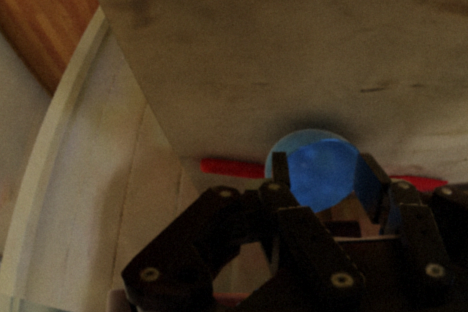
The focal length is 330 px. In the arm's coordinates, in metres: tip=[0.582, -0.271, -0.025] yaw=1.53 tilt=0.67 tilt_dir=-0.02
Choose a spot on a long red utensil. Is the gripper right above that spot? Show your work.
Long red utensil: at (212, 167)
Going straight down, the gripper lands at: (311, 88)
Error right in the picture ≈ -0.070 m
Error up in the picture ≈ -0.092 m
Picture right, in the arm's axes = (cos(yaw), sin(yaw)) = (cos(1.53), sin(1.53)) = (0.041, 0.999)
Picture up, in the arm's axes = (-sin(yaw), cos(yaw)) = (-0.999, 0.041)
Move = error right × picture right + error up × picture up = -0.070 × (0.041, 0.999) + (-0.092) × (-0.999, 0.041) = (0.089, -0.074) m
Target = tip + move = (0.582, -0.271) + (0.089, -0.074) = (0.671, -0.345) m
Distance to move = √(0.089² + (-0.074)²) = 0.116 m
Lined up (within 0.02 m)? 0.116 ≥ 0.02, so no
